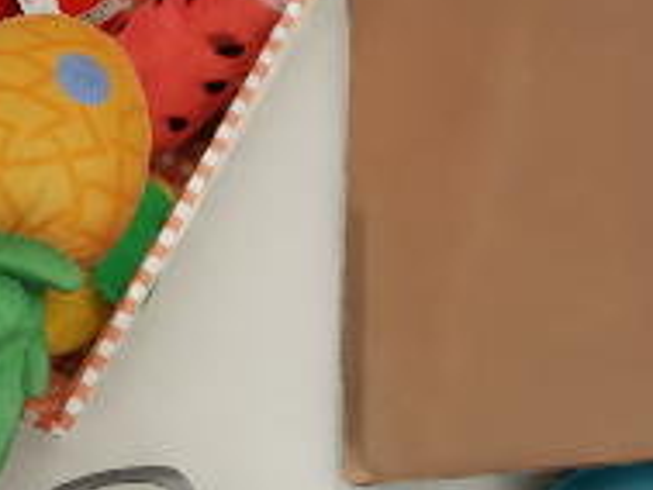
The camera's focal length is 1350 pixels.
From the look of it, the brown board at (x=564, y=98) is 0.498 m from the camera.
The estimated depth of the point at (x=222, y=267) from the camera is 0.550 m.
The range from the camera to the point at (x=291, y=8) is 0.475 m.
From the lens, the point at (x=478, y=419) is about 0.488 m away.
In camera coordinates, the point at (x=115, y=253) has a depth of 0.497 m.
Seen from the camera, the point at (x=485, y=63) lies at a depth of 0.525 m.
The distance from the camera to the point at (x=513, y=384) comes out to 0.482 m.
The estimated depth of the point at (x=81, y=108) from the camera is 0.442 m.
